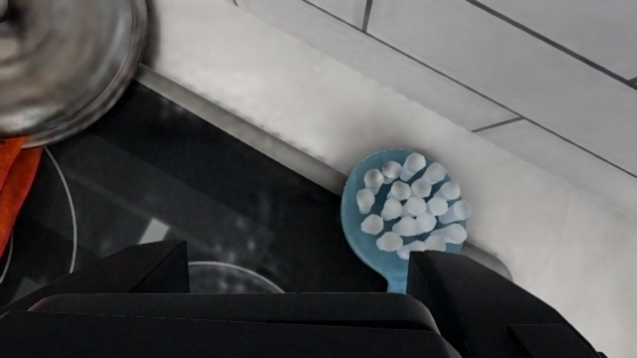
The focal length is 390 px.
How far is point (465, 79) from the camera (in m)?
0.10
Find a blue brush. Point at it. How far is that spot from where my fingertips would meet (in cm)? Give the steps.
Where the fingertips would meet: at (295, 279), depth ≈ 9.6 cm
Blue brush: at (393, 215), depth ≈ 11.5 cm
Forward = object depth - fingertip depth = 11.5 - 9.6 = 1.9 cm
Right of the fingertips ≈ 2.8 cm
Down from the fingertips ≈ -1.4 cm
Total distance = √(forward² + right² + down²) = √(1.9² + 2.8² + (-1.4)²) = 3.7 cm
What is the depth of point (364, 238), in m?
0.13
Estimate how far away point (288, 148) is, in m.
0.14
